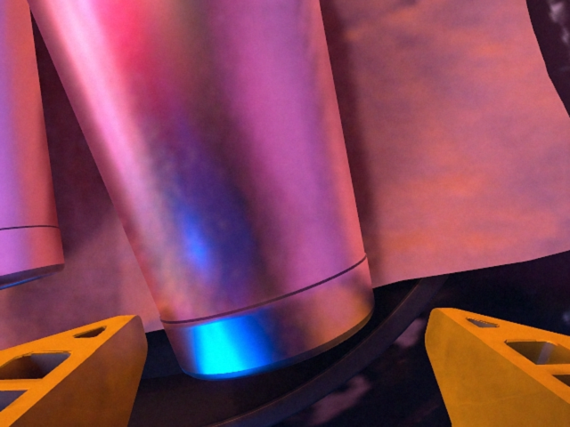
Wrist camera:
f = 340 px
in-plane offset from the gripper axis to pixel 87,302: Left by 7.9 cm, down by 2.3 cm.
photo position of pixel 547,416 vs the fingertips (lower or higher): Lower.
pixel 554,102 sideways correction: Right by 8.6 cm.
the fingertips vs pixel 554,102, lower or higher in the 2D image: Lower.
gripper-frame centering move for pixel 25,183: Left by 8.1 cm, up by 3.2 cm.
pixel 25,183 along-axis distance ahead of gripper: 3.1 cm.
